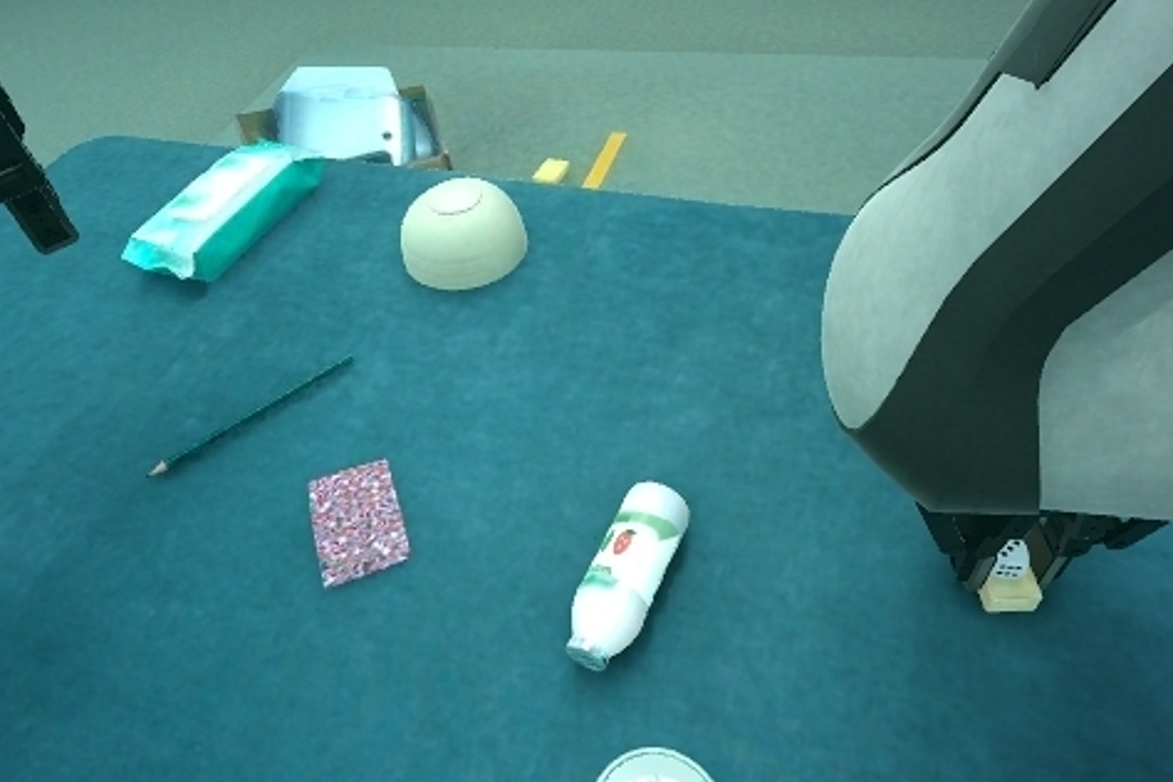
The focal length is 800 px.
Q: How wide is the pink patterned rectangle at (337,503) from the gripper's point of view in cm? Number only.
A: 5.7
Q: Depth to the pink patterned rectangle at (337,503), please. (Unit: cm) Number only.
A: 53.8
